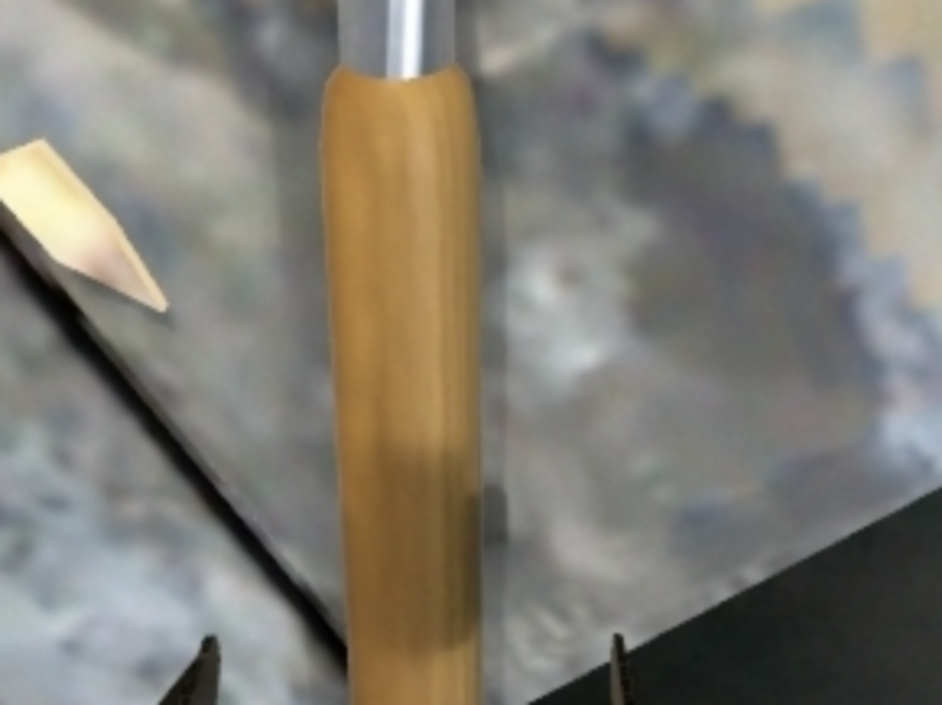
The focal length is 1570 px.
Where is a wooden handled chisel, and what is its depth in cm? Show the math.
Position in the image: (378, 125)
Endpoints: (328, 276), (480, 275)
Span in pixels = sqrt((480 - 328)^2 + (276 - 275)^2) = 152 px
True span ≈ 1.2 cm
Distance from the camera = focal length * true span / span in pixels = 1570 * 1.2 / 152 = 12.4 cm
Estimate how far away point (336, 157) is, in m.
0.117
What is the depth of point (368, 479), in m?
0.128
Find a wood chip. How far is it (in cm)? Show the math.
Position in the image: (60, 209)
Endpoints: (7, 153), (140, 301)
Span in pixels = sqrt((140 - 7)^2 + (301 - 153)^2) = 199 px
True span ≈ 1.6 cm
Distance from the camera = focal length * true span / span in pixels = 1570 * 1.6 / 199 = 12.6 cm
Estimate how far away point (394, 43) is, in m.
0.112
